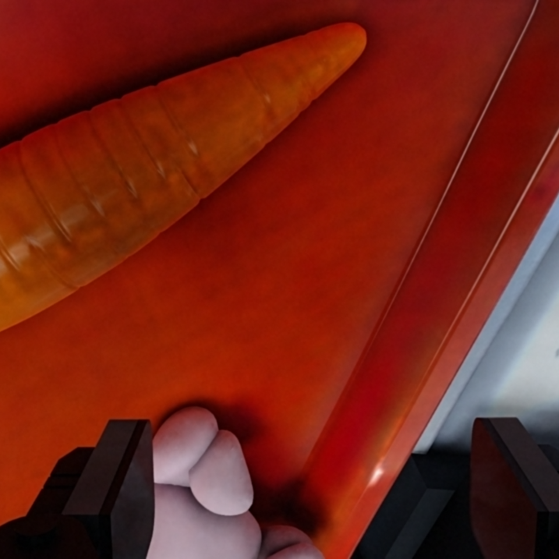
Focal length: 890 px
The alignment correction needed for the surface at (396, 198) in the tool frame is 2.1 centimeters right and 4.0 centimeters up.
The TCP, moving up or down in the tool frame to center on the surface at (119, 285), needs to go 2.2 centimeters up.
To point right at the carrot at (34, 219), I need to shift 4.8 centimeters left and 4.4 centimeters up.
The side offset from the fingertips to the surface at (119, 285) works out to 4.1 centimeters left.
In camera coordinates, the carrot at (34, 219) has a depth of 15.2 centimeters.
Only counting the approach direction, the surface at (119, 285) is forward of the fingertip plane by 5.0 centimeters.
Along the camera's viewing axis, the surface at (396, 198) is 20.2 centimeters out.
